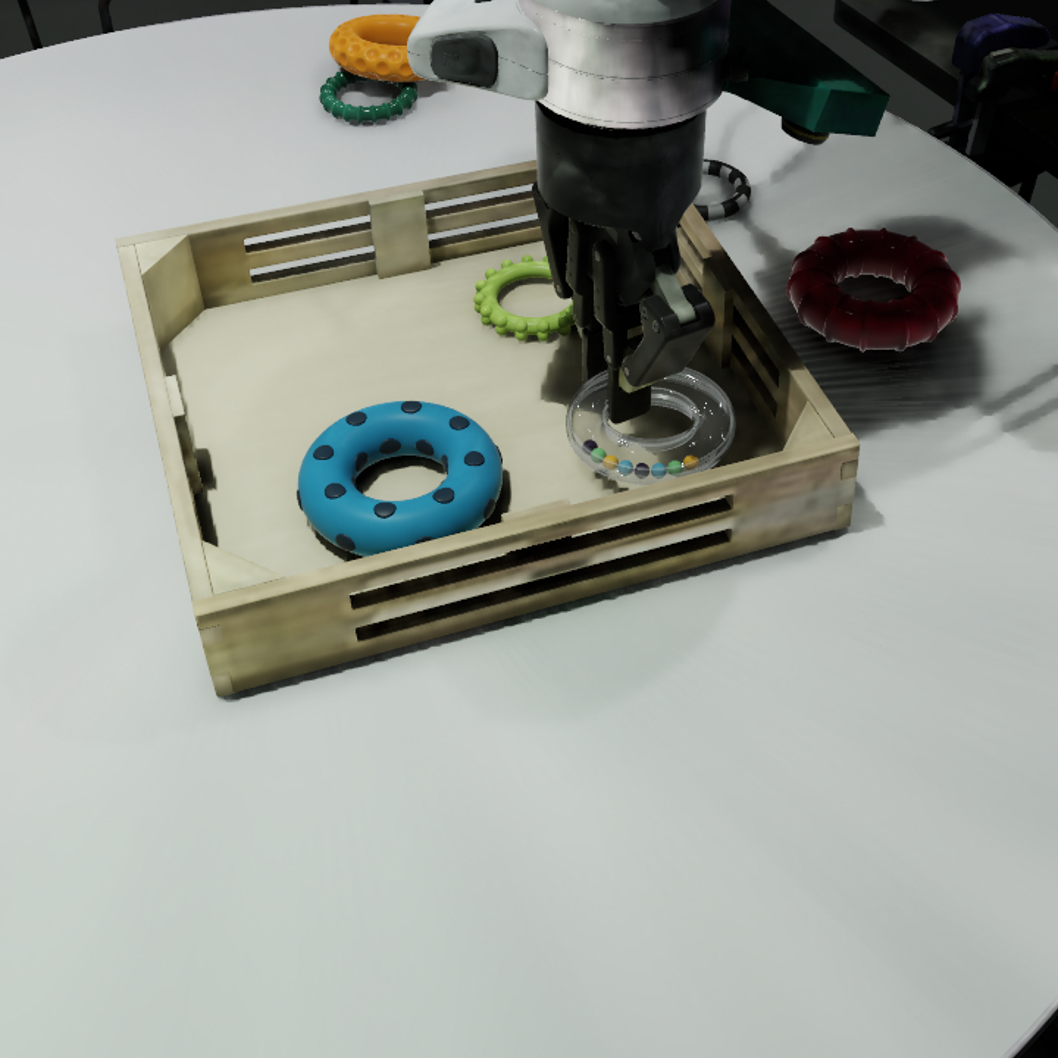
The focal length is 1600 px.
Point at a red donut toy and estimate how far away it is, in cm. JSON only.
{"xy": [936, 303], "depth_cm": 86.4}
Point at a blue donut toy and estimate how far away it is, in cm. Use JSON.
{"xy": [357, 447], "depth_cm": 77.2}
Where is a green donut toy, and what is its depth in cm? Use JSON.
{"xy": [523, 326], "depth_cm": 86.2}
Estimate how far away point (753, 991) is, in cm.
59.0
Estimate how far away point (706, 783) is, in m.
0.658
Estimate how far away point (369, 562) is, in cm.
67.6
